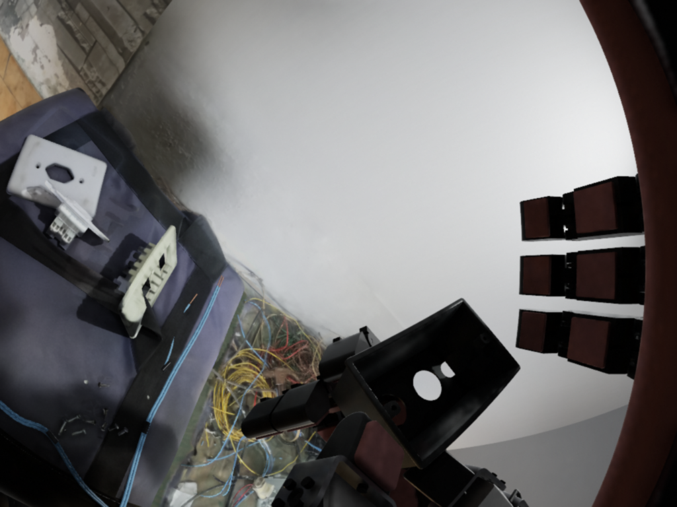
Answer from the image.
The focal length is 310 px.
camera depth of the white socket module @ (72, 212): 9.1 inches
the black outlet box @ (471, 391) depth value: 7.4 inches
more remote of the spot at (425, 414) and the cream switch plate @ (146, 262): the cream switch plate @ (146, 262)
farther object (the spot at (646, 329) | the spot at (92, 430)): the spot at (92, 430)
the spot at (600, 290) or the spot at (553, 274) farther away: the spot at (553, 274)
